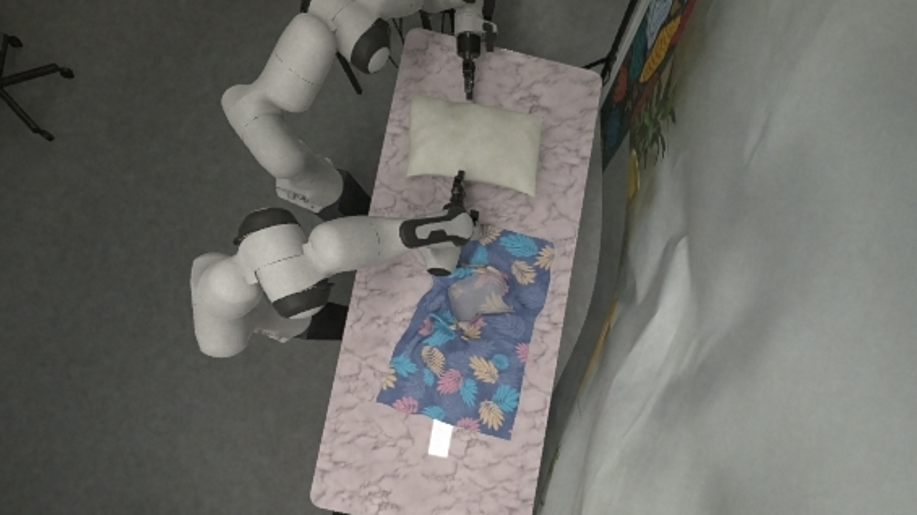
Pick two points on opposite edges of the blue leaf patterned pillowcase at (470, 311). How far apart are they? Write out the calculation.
True size: about 65.6 cm
Opposite edges: (442, 422), (493, 225)
Size in pixels = sqrt((493 - 442)^2 + (422 - 225)^2) = 203 px
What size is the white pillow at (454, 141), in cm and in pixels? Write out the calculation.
True size: about 41.5 cm
Opposite edges: (409, 134), (538, 156)
Size in pixels = sqrt((538 - 409)^2 + (156 - 134)^2) = 131 px
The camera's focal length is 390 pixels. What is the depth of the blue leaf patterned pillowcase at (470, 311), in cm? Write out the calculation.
Distance from the camera = focal length * true size / size in pixels = 390 * 65.6 / 203 = 126.0 cm
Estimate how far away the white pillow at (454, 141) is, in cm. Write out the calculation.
Distance from the camera = focal length * true size / size in pixels = 390 * 41.5 / 131 = 123.5 cm
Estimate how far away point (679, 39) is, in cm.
106.6
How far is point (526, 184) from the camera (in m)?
1.224
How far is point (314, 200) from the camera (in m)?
1.250
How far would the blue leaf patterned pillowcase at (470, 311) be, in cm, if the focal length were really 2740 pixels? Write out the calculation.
Distance from the camera = focal length * true size / size in pixels = 2740 * 65.6 / 203 = 885.4 cm
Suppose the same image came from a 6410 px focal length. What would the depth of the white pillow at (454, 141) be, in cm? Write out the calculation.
Distance from the camera = focal length * true size / size in pixels = 6410 * 41.5 / 131 = 2030.6 cm
